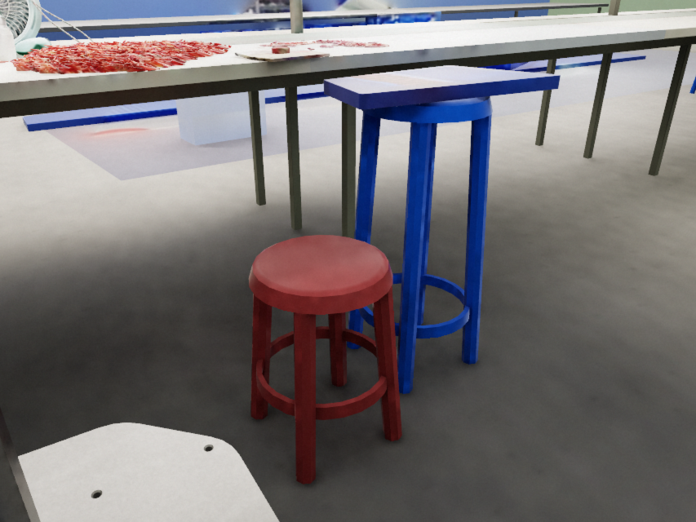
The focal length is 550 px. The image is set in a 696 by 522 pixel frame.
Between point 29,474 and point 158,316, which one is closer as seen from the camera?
point 29,474

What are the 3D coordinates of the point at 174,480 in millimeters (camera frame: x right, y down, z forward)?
(-213, 269, 673)

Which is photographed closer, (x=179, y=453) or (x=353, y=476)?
(x=179, y=453)

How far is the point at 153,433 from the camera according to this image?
29.28 inches

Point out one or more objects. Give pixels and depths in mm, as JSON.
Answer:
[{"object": "blue stool", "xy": [464, 109], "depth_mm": 1166}, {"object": "blue rectangular slab", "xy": [498, 84], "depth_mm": 1207}, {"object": "white bottle", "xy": [4, 33], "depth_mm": 1204}, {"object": "red stool", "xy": [365, 279], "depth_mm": 1057}]

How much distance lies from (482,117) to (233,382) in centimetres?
90.9

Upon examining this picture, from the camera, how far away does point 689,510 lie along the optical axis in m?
1.123

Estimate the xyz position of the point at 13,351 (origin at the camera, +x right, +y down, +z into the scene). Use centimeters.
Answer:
(-97.3, 26.5, 158.5)

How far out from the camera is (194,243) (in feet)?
7.443

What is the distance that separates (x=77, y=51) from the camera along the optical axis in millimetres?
1100

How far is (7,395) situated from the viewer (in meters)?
1.415

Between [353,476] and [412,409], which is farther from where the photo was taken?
[412,409]

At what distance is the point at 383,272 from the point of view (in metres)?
1.093

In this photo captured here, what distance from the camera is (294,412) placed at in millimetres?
1128

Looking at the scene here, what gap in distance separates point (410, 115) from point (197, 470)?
80.4 centimetres

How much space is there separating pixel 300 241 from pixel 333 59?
16.79 inches

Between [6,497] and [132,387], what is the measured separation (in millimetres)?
1283

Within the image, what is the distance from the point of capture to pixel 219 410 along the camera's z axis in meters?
1.371
